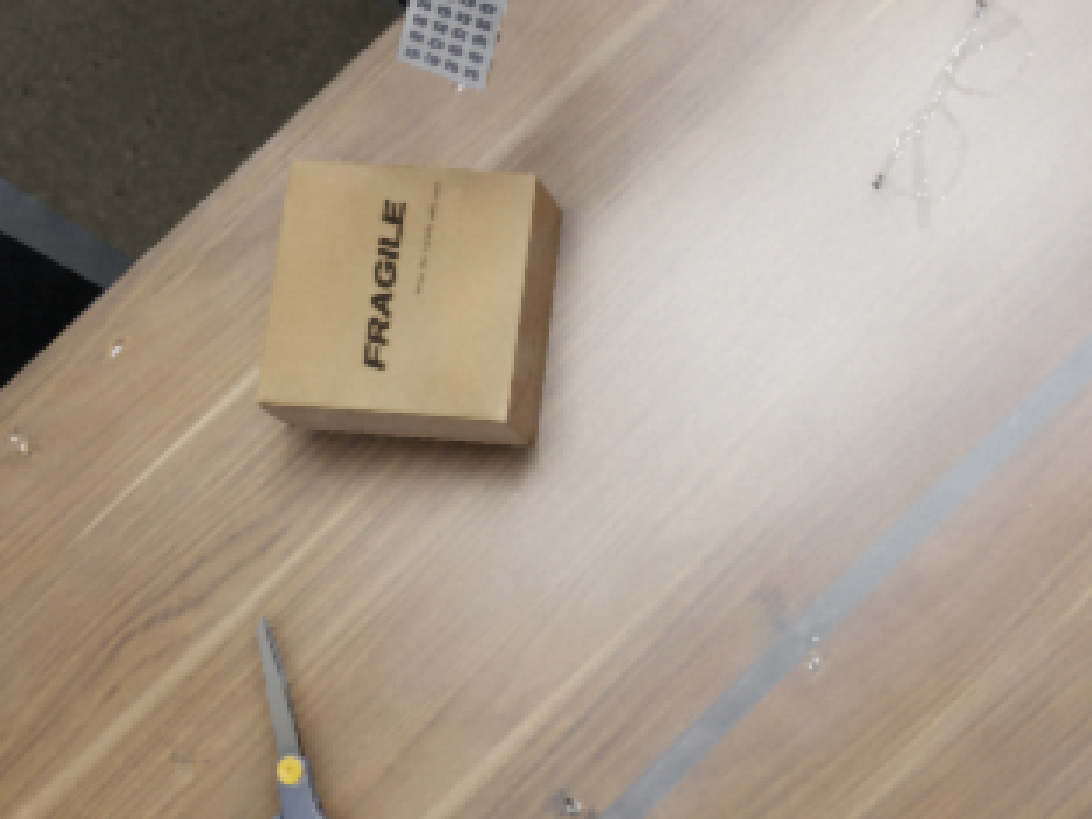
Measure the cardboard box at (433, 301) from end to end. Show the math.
Physical size ≈ 17.0 cm
Endpoints: (269, 289), (552, 311)
Size in the image = sqrt((552 - 269)^2 + (311 - 289)^2) = 284 px
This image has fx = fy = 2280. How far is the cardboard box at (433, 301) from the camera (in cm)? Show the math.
Depth = focal length * physical size / size in the image = 2280 * 17.0 / 284 = 136.5 cm
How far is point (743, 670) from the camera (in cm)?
135.5
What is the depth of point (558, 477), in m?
1.394
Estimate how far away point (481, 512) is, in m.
1.397
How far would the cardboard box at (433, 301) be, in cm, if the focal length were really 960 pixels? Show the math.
Depth = focal length * physical size / size in the image = 960 * 17.0 / 284 = 57.5 cm
